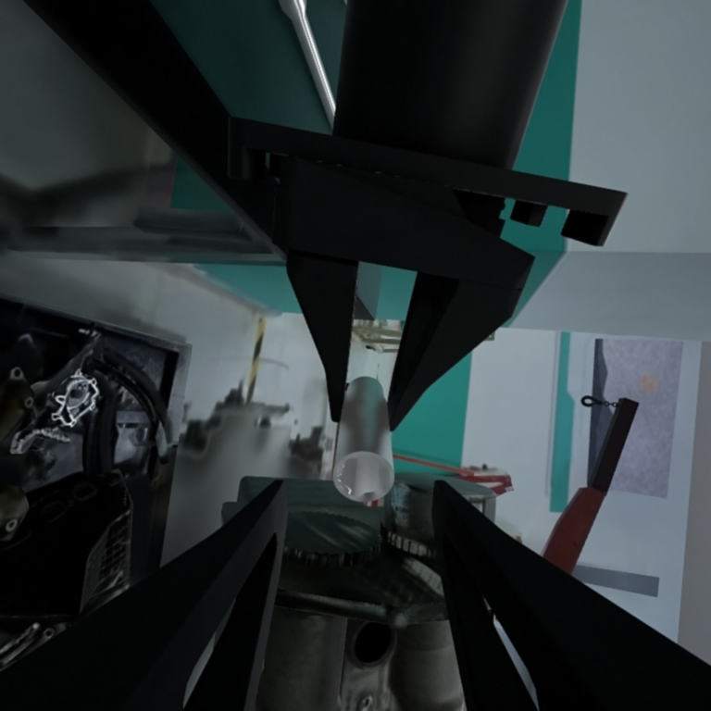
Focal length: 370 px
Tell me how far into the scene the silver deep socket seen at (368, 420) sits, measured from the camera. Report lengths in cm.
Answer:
13.7 centimetres
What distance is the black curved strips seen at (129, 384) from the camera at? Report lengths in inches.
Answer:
32.3 inches
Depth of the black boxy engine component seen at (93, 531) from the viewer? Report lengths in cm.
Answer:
72.3 centimetres
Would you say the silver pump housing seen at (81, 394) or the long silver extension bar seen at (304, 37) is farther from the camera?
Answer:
the silver pump housing
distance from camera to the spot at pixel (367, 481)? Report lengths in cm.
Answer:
13.0 centimetres
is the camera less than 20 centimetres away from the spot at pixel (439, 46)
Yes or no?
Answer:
yes
